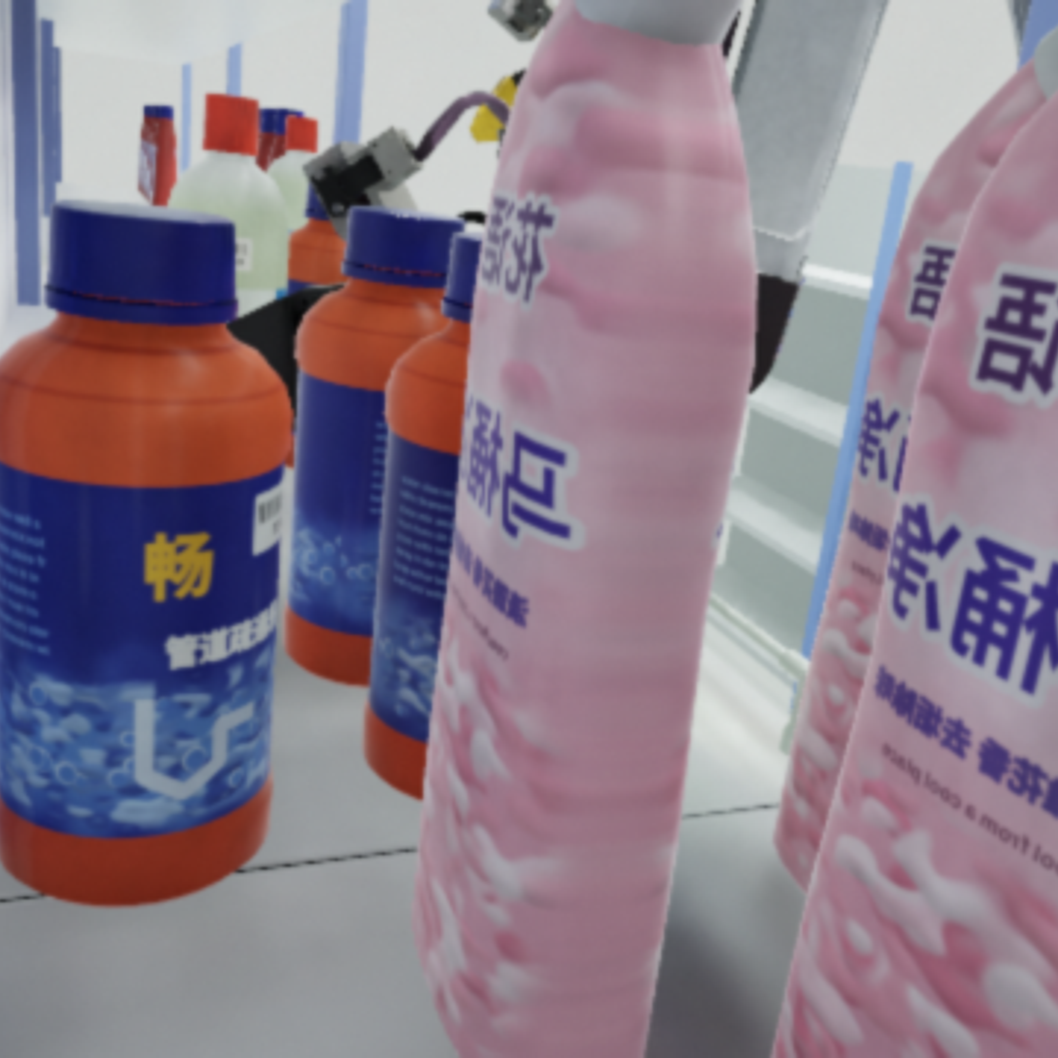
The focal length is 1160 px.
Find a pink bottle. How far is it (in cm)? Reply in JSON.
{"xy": [565, 324], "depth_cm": 19.9}
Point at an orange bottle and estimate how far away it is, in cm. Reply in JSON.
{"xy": [142, 368], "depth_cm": 25.5}
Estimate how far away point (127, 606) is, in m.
0.264
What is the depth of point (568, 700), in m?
0.215
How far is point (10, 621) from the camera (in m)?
0.271
